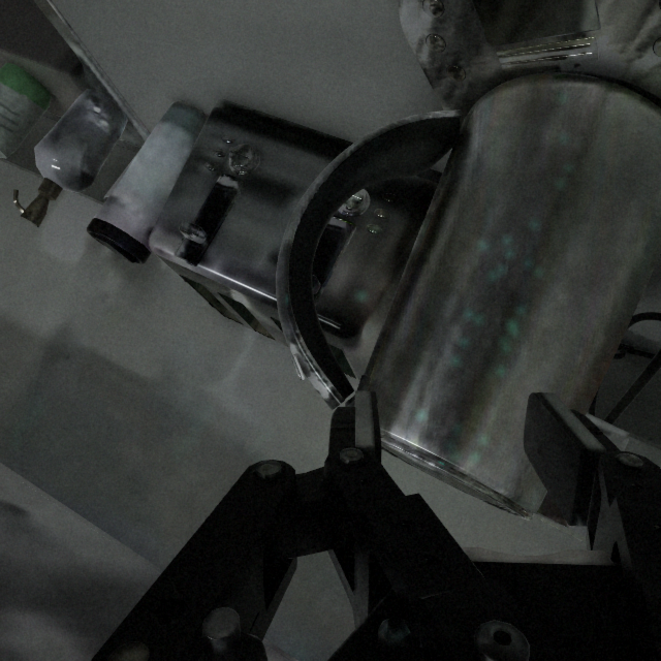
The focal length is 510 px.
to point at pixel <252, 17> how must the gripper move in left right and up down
111 millimeters to the left and 186 millimeters up
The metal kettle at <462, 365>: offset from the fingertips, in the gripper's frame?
24 millimeters to the right, 18 millimeters down and 88 millimeters forward
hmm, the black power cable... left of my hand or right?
right
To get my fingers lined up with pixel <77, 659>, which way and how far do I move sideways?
235 millimeters to the left
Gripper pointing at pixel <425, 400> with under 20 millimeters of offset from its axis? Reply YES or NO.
NO
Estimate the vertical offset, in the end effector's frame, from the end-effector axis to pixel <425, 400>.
36 millimeters down
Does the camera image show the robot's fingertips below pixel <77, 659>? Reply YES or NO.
NO
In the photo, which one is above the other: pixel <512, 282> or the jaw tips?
pixel <512, 282>
